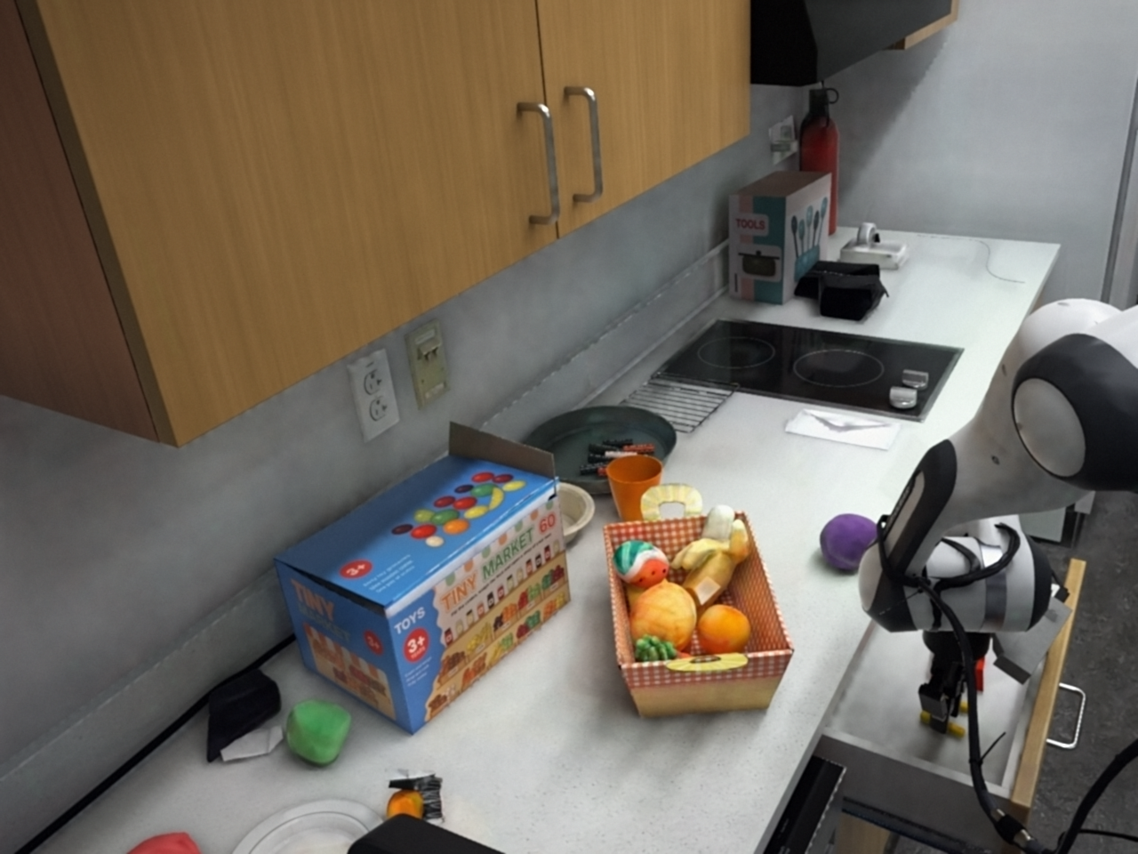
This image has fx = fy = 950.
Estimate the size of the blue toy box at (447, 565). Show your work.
True size ≈ 36.9 cm
Opposite edges: (311, 670), (559, 480)
Apparent size = √((559 - 311)² + (670 - 480)²) = 312 px
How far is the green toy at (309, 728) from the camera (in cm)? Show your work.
True size ≈ 6.7 cm
Opposite edges: (287, 720), (344, 743)
Apparent size = √((344 - 287)² + (743 - 720)²) = 61 px
Depth = focal length × true size / apparent size = 950 × 6.7 / 61 = 104.3 cm
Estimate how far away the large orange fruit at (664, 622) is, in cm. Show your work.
True size ≈ 7.4 cm
Opposite edges: (629, 622), (695, 622)
Apparent size = 695 - 629 = 66 px
Depth = focal length × true size / apparent size = 950 × 7.4 / 66 = 106.5 cm
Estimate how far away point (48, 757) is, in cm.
94.7
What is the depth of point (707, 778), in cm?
95.8
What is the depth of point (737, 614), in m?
1.068
